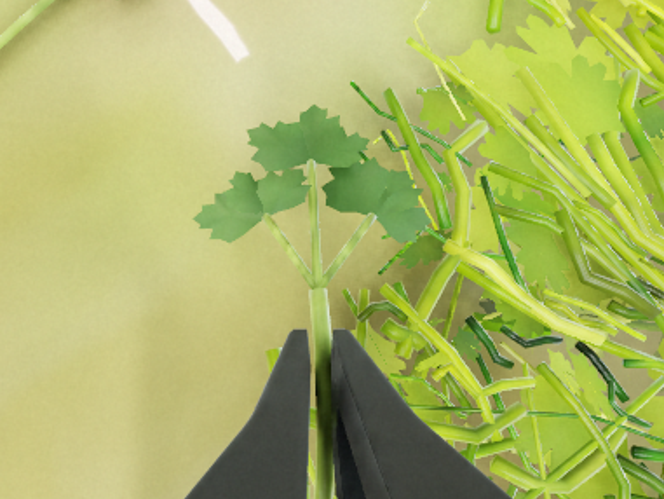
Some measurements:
How far does pixel <534, 281> lie from the point of view of this shot?
Options: 4 cm | 33 cm | 8 cm | 17 cm
Answer: 17 cm
does pixel <549, 121> exceed 9 cm in distance from the camera
Options: No | Yes
Answer: Yes
How far away from the viewer does pixel <426, 457> sit?
Options: 16 cm | 10 cm | 6 cm
Answer: 6 cm
Tell me the distance between the camera and pixel <546, 77>.
Options: 9 cm | 18 cm
Answer: 18 cm
I want to know how far pixel <541, 255> is from the camera.
Options: 17 cm | 25 cm
Answer: 17 cm
Estimate the true distance between pixel <546, 77> and pixel <502, 116>.
Options: 4 cm | 2 cm
Answer: 2 cm
What depth would a depth sensor at the camera report for pixel <502, 116>?
Options: 12 cm | 18 cm
Answer: 18 cm
